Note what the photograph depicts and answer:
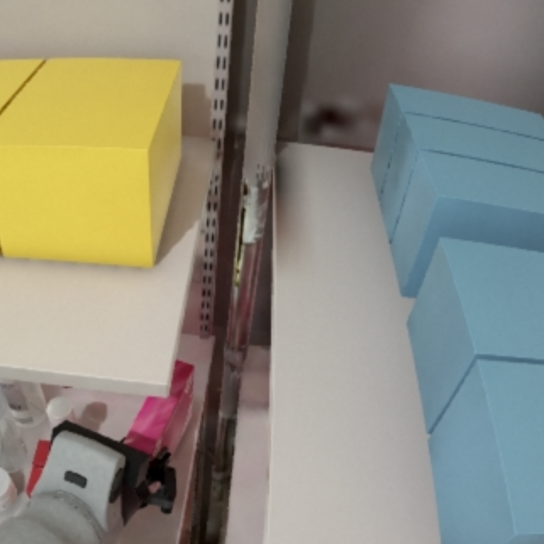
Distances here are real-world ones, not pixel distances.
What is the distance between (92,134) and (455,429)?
0.323 m

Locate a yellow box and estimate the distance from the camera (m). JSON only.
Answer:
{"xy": [111, 166], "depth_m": 0.394}

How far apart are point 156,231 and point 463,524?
1.067 feet

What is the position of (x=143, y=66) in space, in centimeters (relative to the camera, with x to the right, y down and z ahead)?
(-11.7, -19.6, 49.9)

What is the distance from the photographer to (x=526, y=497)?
9.45 inches

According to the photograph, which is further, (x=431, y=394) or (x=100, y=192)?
(x=100, y=192)

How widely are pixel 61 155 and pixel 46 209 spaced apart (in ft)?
0.181

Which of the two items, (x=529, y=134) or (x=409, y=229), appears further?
(x=529, y=134)

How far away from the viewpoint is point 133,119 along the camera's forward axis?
0.418 m

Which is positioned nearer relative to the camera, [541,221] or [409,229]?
[541,221]

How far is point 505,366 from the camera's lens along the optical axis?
0.302m

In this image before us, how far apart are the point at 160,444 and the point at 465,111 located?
0.488 m

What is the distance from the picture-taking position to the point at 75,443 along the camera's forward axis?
17.20 inches

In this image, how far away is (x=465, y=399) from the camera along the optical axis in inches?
12.28

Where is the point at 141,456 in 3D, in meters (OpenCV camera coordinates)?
(-0.114, 0.163, 0.466)

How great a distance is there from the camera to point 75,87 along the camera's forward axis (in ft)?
1.502

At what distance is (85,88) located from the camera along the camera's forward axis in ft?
1.495

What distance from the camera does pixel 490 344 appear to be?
1.029 feet
